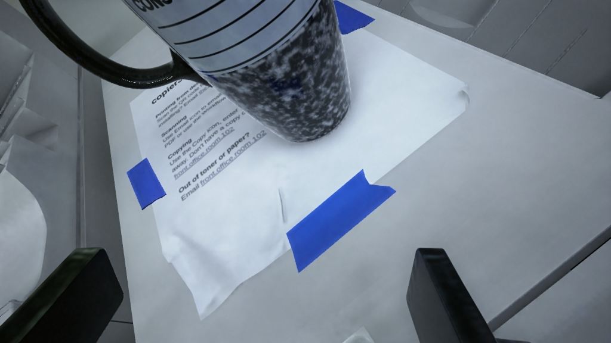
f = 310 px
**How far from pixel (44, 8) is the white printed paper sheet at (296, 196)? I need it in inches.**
5.9 inches

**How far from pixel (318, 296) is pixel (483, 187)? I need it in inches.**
3.7 inches

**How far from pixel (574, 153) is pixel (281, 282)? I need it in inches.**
5.9 inches

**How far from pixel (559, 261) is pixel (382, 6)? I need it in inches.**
13.1 inches

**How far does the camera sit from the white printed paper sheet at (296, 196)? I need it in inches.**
7.3 inches

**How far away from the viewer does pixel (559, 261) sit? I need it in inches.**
4.7 inches

